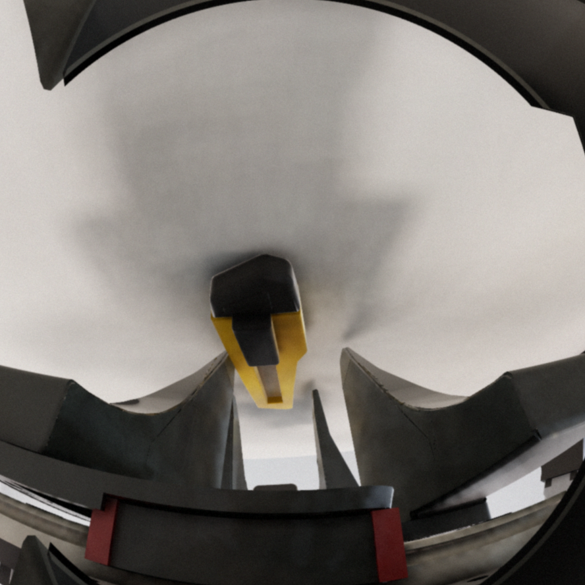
(1) Which one is less far from the gripper tips: the surface at 483,297 or the surface at 437,367?
Solution: surface at 483,297
(2) how far is the surface at 421,381 in front of gripper along the direction its pointing
[inches] Leave out the unit.
Solution: 1.3
(3) how far sideways is the surface at 421,381 from the tool tip
[inches] Leave out the unit. Count right as positive.
Solution: +4.0
